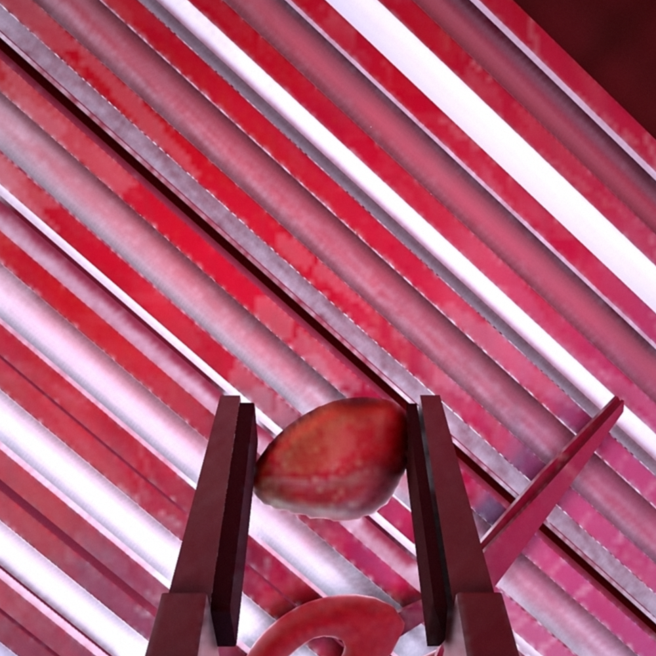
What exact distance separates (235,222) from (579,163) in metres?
0.103

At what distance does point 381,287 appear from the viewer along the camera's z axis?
0.647ft

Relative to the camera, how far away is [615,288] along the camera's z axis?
187 millimetres

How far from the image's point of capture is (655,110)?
0.748 ft

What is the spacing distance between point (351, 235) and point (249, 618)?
0.116 m

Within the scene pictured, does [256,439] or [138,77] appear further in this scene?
[138,77]

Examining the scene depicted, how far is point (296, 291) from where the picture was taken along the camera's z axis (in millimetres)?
217

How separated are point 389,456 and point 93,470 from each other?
0.101 meters

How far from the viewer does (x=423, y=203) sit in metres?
0.183

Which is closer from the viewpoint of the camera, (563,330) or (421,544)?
(421,544)

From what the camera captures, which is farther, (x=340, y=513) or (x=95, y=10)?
(x=95, y=10)

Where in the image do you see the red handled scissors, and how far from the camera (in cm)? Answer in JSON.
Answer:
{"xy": [328, 616], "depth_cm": 17.6}

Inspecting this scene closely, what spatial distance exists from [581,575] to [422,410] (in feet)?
0.313

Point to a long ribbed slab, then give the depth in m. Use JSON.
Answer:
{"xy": [185, 117], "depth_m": 0.191}

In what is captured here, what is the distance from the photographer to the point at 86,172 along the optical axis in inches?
7.47

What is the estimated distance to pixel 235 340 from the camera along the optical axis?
0.641 feet

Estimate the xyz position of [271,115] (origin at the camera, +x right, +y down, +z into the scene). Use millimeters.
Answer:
(-18, -67, 212)

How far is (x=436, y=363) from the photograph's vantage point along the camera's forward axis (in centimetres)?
20.0

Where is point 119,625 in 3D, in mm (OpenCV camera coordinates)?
(-61, 86, 195)
